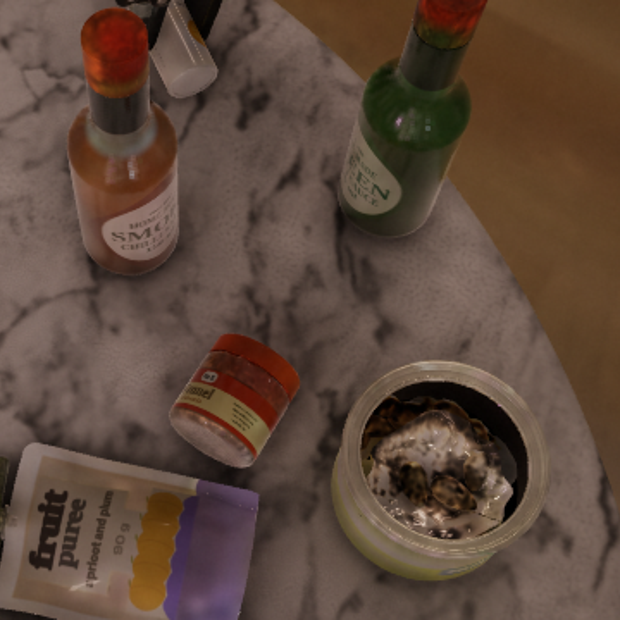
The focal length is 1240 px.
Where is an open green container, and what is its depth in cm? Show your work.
Pixel: (431, 419)
Opposite edges: (344, 531), (526, 403)
Span in pixels = sqrt((526 - 344)**2 + (531 - 403)**2) = 223 px
Real span ~ 9.9 cm
Depth = focal length * real span / span in pixels = 1240 * 9.9 / 223 = 55.0 cm
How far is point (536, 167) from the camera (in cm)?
148.4
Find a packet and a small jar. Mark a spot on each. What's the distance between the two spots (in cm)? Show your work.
Packet: pixel (116, 510), depth ~ 55.3 cm
Small jar: pixel (226, 390), depth ~ 55.2 cm
Offset in the image plane ~ 7.3 cm
Depth offset = 55.3 - 55.2 = 0.1 cm
Straight-line distance = sqrt(offset in the image plane**2 + depth offset**2) = sqrt(7.3**2 + 0.1**2) = 7.3 cm
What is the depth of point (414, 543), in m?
0.509
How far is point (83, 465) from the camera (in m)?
0.574
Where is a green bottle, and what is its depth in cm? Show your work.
Pixel: (386, 197)
Opposite edges: (356, 114), (456, 149)
Span in pixels = sqrt((456 - 356)**2 + (149 - 114)**2) = 106 px
Real span ~ 4.7 cm
Depth = focal length * real span / span in pixels = 1240 * 4.7 / 106 = 55.0 cm
